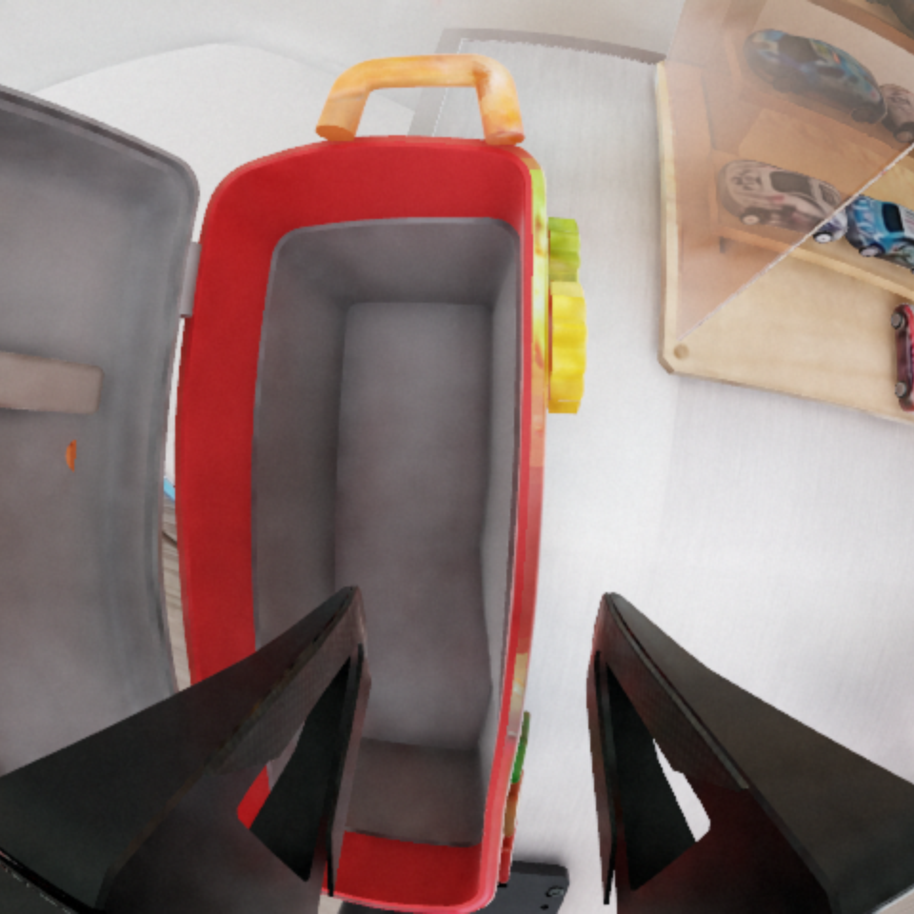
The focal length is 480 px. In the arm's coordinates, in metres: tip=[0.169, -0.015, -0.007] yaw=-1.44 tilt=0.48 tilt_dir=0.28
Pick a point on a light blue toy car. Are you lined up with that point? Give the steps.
Light blue toy car: pixel (865, 223)
Where the gripper would land: (495, 547)
Gap right in the image ≈ 0.171 m
Gap up in the image ≈ 0.146 m
Image right, in the arm's axes = (cos(yaw), sin(yaw)) = (cos(-1.44), sin(-1.44)) = (0.130, -0.991)
Image up, in the arm's axes = (-sin(yaw), cos(yaw)) = (0.991, 0.130)
Move = gap right · image right + gap up · image up = 0.171 · (0.130, -0.991) + 0.146 · (0.991, 0.130) = (0.167, -0.150) m
Target = tip + move = (0.169, -0.015) + (0.167, -0.150) = (0.336, -0.165) m
Distance to move = √(0.167² + (-0.150)²) = 0.224 m
Lined up (within 0.02 m)? 0.224 ≥ 0.02, so no
